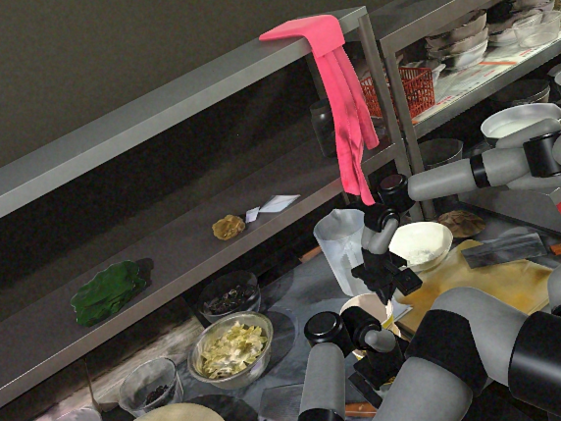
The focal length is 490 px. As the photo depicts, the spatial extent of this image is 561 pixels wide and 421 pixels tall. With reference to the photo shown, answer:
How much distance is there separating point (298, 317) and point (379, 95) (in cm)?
65.5

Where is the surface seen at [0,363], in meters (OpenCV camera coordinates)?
(-0.688, 0.376, 1.161)

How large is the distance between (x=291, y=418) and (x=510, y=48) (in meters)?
1.381

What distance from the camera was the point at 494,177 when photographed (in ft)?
2.916

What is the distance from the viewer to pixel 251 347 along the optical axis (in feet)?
4.067

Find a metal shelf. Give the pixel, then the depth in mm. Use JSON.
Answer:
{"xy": [498, 81], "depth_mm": 1519}

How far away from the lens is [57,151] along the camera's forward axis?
114.2 cm

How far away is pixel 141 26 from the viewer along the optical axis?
135.1 centimetres

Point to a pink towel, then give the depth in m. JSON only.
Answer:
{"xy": [347, 112], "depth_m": 1.221}

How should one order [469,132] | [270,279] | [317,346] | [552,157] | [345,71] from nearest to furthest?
[317,346], [552,157], [345,71], [270,279], [469,132]

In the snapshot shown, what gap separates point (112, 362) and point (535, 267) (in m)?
1.168

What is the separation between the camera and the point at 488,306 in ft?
1.790

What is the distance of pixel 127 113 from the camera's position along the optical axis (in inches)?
48.27

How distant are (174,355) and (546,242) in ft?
3.429

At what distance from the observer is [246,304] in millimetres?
1387

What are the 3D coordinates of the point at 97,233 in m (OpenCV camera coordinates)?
(-0.554, 0.068, 1.444)

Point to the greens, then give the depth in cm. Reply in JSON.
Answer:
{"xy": [91, 300], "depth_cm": 114.3}

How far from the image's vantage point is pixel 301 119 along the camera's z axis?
1.670 m

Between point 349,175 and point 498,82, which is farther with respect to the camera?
point 498,82

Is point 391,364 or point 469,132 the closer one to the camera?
point 391,364
